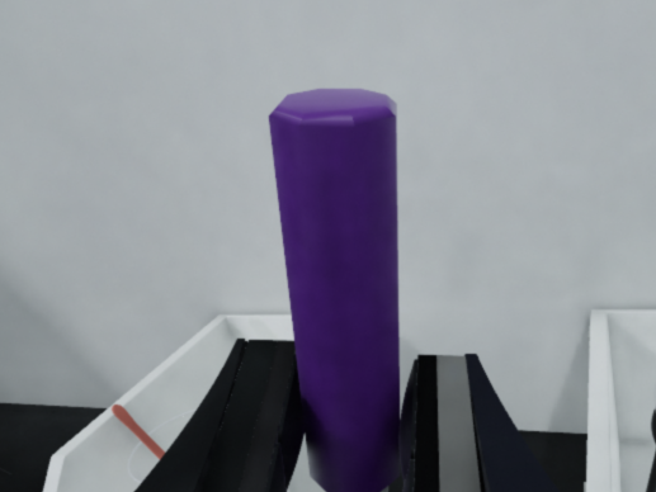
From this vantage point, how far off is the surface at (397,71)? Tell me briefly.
It's roughly 0.369 m from the lens.
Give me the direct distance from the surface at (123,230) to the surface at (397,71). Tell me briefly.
I'd say 0.290 m.
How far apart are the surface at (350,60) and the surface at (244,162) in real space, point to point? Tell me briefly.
Around 0.120 m, point to point.
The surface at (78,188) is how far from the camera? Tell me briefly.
It's roughly 0.528 m from the lens.
